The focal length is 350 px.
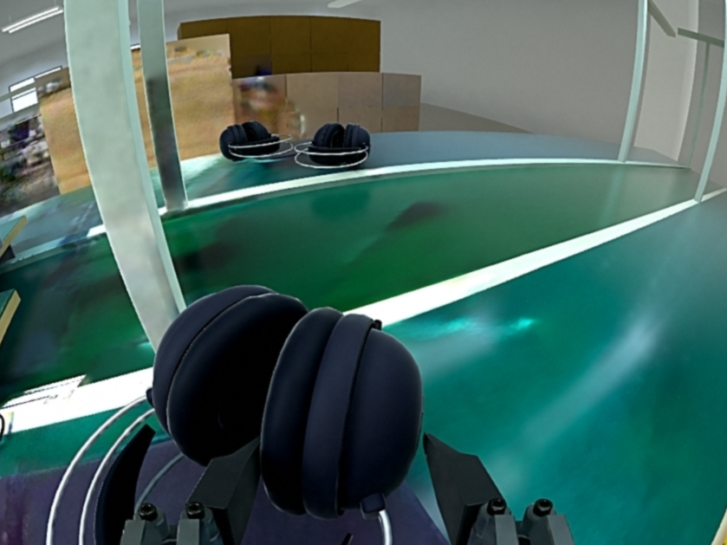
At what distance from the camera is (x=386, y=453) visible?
117 mm

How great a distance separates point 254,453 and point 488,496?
81 mm

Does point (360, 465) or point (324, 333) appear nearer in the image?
point (360, 465)

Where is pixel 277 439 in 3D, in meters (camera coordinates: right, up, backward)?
(-0.029, -0.059, -0.109)

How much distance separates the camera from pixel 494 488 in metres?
0.085

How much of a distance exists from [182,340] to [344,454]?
8.3cm

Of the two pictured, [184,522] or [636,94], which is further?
[636,94]

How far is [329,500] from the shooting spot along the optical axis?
11.0 cm

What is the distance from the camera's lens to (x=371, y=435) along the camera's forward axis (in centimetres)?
11.5

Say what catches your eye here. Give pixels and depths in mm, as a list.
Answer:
- headset [256, 340]: 146 mm

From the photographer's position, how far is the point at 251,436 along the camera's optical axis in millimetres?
172

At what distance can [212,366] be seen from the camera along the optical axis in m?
0.128

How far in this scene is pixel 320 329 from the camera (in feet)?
0.450

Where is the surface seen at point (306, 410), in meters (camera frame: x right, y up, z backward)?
(-0.020, -0.049, -0.115)

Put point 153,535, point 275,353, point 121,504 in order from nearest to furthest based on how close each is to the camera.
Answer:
point 153,535
point 121,504
point 275,353

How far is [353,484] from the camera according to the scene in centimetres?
11.4

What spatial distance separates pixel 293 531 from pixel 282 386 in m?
0.143
